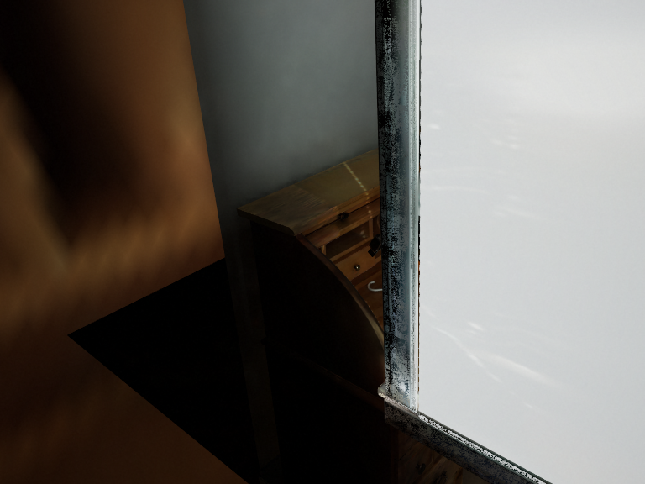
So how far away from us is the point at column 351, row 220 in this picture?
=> 164cm
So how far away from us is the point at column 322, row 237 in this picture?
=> 156cm
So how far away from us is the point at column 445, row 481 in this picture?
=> 180cm
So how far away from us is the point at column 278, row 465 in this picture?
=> 214cm
